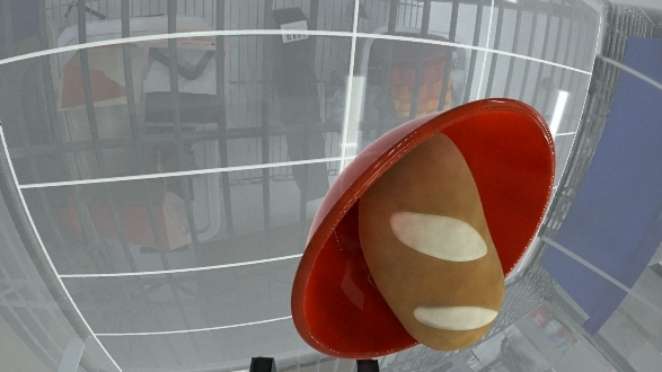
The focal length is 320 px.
Is the point at (x=381, y=315) positioned less than 20 centimeters from the arm's fingertips? (yes/no) yes
What does the arm have to do, in the gripper's frame, to bring its fingertips to the brown oval toy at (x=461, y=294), in cm? Roughly is fine. The move is 7 centimeters to the right, 0 centimeters up and 3 centimeters forward.
Does the end effector need a leftward or rightward shift to align with the point at (x=450, y=156)? Right, no doubt.
how much up/down does the arm need to go, in the gripper frame, to face the point at (x=450, y=156) straight on
Give it in cm. Roughly is fine. Approximately 6 centimeters up.
What advance is still needed to bring the fingertips level with the point at (x=535, y=210), in cm? Roughly is fine. Around 8 centimeters forward.
